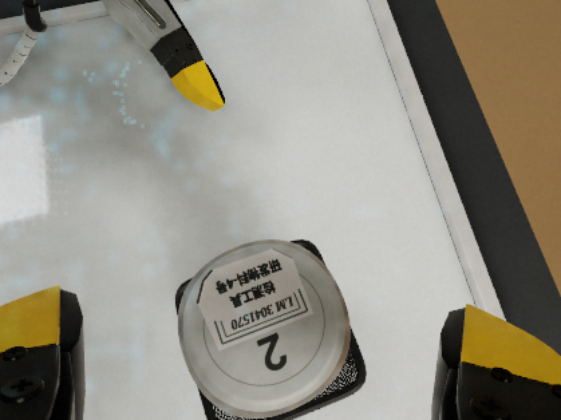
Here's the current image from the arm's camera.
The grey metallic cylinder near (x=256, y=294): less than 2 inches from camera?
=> no
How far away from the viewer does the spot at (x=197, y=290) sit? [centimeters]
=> about 12.4 centimeters
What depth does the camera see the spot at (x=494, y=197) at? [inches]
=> about 14.1 inches
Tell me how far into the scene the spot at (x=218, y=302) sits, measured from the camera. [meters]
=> about 0.123 meters
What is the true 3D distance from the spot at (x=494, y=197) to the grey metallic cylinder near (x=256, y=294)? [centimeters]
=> about 30.3 centimeters
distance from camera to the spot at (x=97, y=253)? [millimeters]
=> about 340 millimeters
